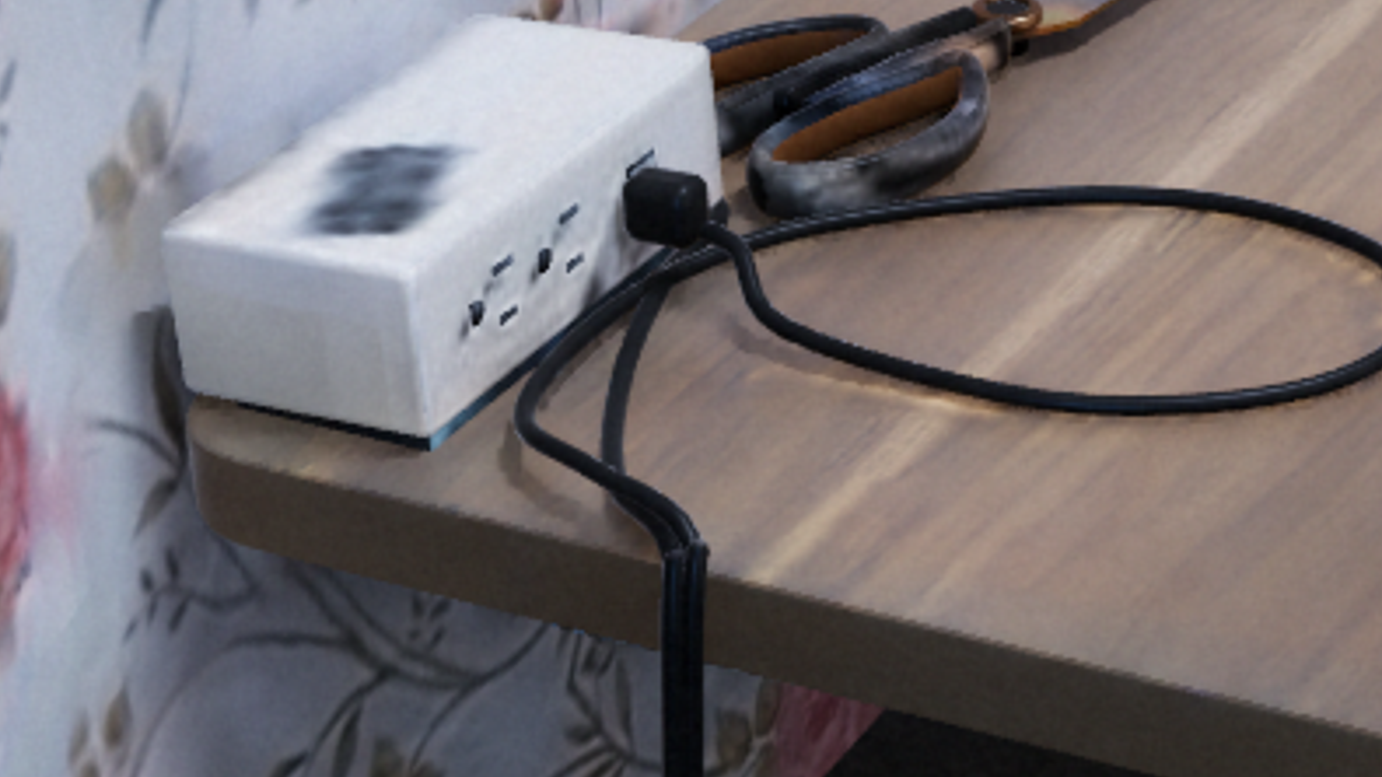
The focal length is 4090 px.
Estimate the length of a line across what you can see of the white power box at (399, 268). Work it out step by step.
Real span ≈ 15.4 cm
Endpoints: (213, 395), (709, 57)
Apparent span = sqrt((709 - 213)^2 + (395 - 57)^2) = 600 px
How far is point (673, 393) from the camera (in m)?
0.97
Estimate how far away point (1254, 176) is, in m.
1.06
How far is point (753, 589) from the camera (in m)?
0.89
